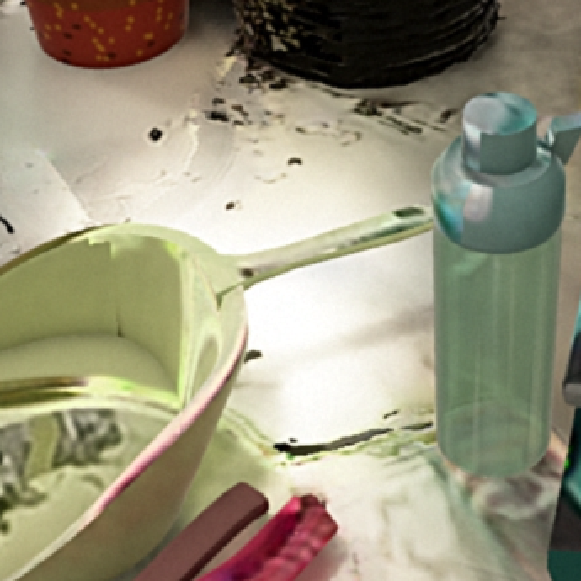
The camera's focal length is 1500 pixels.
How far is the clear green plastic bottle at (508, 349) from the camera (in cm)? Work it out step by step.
Physical span ~ 6.6 cm
Edges: (434, 349), (555, 349)
Apparent span = 555 - 434 = 121 px
Distance from the camera = focal length * physical span / apparent span = 1500 * 6.6 / 121 = 81.8 cm
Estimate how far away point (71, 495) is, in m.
0.855
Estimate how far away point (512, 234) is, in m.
0.739
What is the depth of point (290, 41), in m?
1.154
